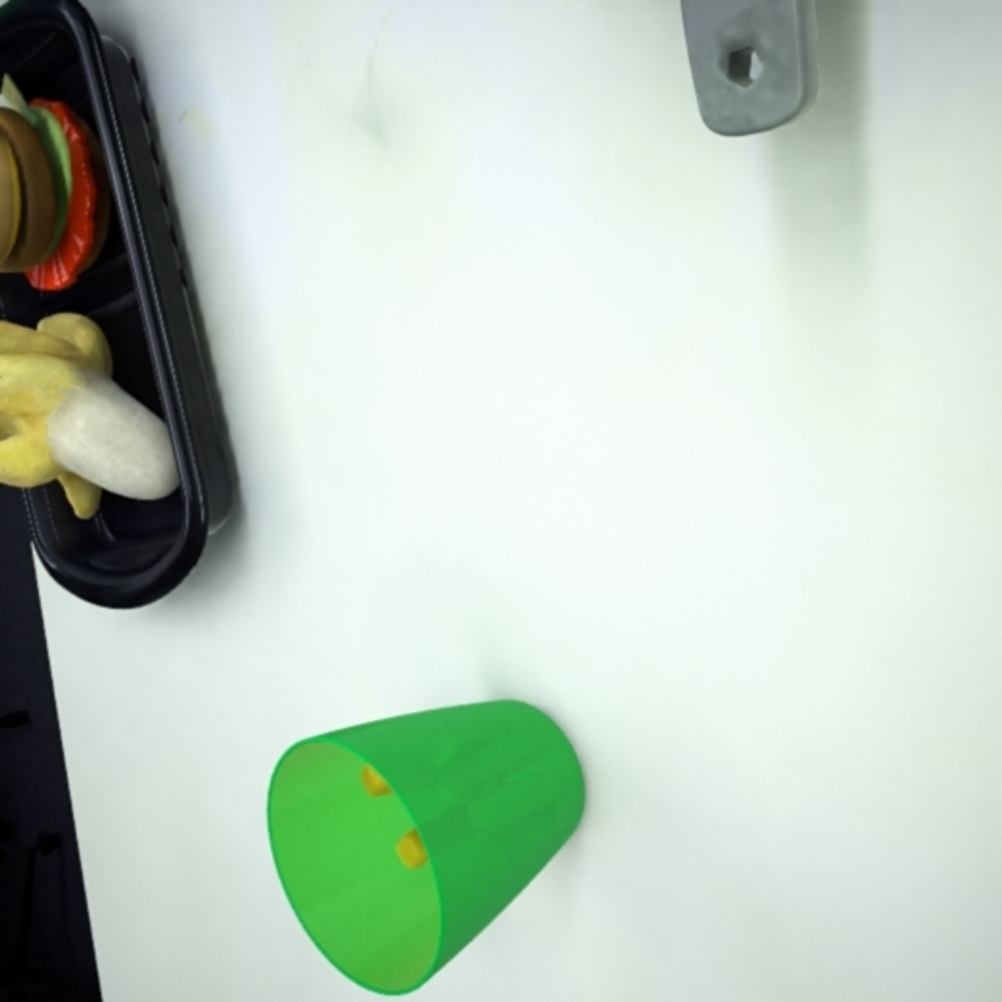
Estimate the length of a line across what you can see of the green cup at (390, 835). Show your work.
True span ~ 9.8 cm
Opposite edges: (299, 921), (529, 704)
Span in the image = sqrt((529 - 299)**2 + (921 - 704)**2) = 316 px
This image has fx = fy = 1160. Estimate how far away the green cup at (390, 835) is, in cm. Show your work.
Distance = focal length * true span / span in the image = 1160 * 9.8 / 316 = 36.0 cm
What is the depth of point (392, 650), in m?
0.434
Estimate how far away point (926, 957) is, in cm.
30.7
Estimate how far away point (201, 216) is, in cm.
46.4
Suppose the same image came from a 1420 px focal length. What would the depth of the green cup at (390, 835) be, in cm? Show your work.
Distance = focal length * true span / span in the image = 1420 * 9.8 / 316 = 44.0 cm
